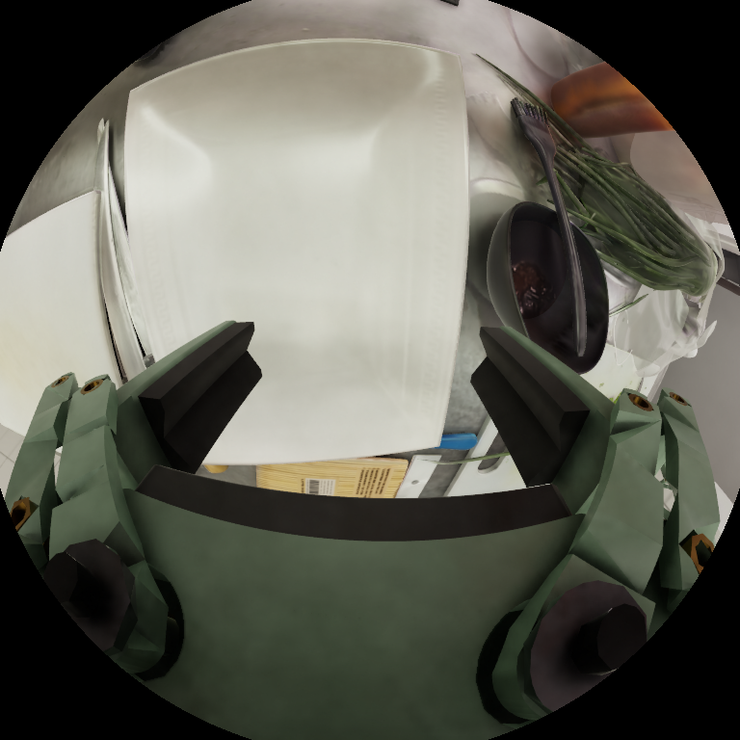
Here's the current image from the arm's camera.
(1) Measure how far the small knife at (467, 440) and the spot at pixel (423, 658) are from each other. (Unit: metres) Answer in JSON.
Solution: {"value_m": 0.260}
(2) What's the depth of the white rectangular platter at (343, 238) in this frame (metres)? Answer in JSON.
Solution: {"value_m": 0.150}
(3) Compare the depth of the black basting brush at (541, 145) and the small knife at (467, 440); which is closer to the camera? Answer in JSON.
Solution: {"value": "black basting brush"}
